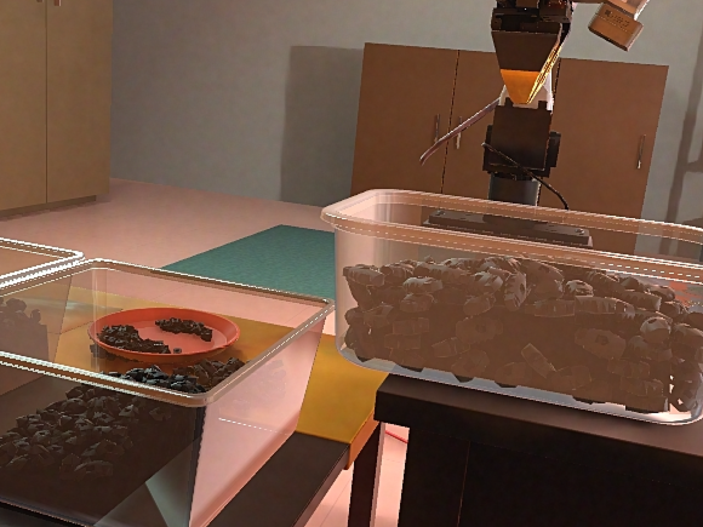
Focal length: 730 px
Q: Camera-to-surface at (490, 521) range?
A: Roughly 41.5 centimetres
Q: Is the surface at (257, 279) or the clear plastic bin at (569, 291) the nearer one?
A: The clear plastic bin at (569, 291)
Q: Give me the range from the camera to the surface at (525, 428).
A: Roughly 37.7 centimetres
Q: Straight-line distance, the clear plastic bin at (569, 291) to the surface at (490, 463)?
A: Roughly 10.9 centimetres
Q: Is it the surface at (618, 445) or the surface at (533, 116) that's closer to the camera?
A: The surface at (618, 445)
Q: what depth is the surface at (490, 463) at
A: Roughly 40.8 centimetres
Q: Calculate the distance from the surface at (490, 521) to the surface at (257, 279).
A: Roughly 199.7 centimetres
